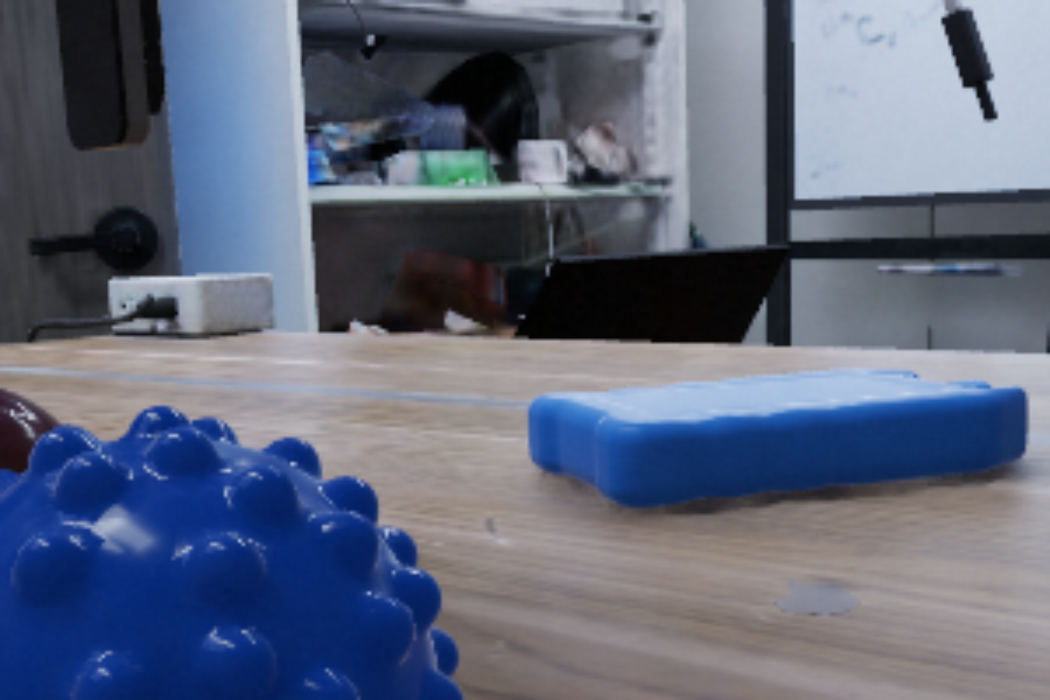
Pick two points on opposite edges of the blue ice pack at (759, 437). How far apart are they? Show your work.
True size ≈ 14.7 cm
Edges: (529, 456), (1028, 415)
Size in pixels = √((1028 - 529)² + (456 - 415)²) = 501 px
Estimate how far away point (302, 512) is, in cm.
14.2
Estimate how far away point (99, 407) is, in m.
0.71
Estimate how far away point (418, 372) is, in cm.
80.5
